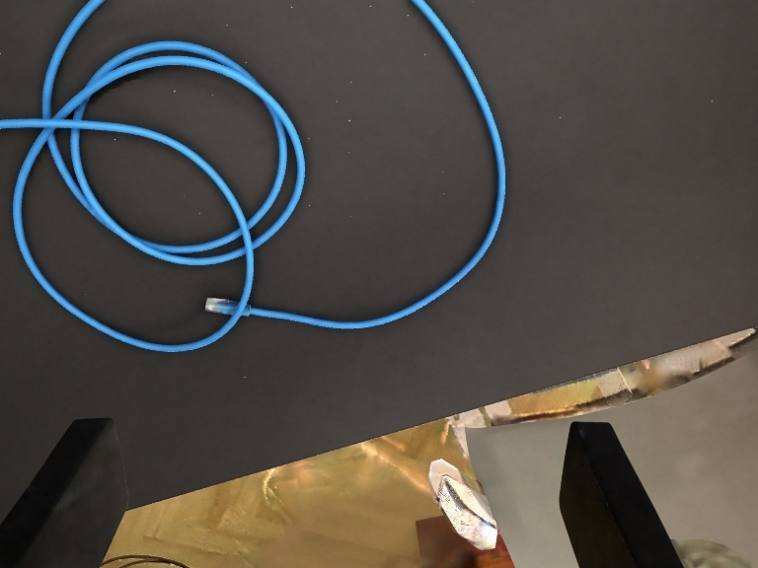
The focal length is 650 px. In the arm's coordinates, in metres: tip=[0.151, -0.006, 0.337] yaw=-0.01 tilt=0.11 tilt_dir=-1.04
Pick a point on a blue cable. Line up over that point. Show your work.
Blue cable: pixel (252, 84)
Where the gripper would land: (337, 45)
Gap right in the image ≈ -0.065 m
Gap up in the image ≈ -0.023 m
Image right, in the arm's axes = (cos(yaw), sin(yaw)) = (cos(-0.01), sin(-0.01)) = (1.000, -0.010)
Image up, in the arm's axes = (-sin(yaw), cos(yaw)) = (0.010, 1.000)
Move = gap right × image right + gap up × image up = -0.065 × (1.000, -0.010) + (-0.023) × (0.010, 1.000) = (-0.065, -0.022) m
New position = tip + move = (0.151, -0.006) + (-0.065, -0.022) = (0.086, -0.028) m
Length of the move = √((-0.065)² + (-0.022)²) = 0.069 m
Already lined up (within 0.02 m)? 0.069 ≥ 0.02, so no
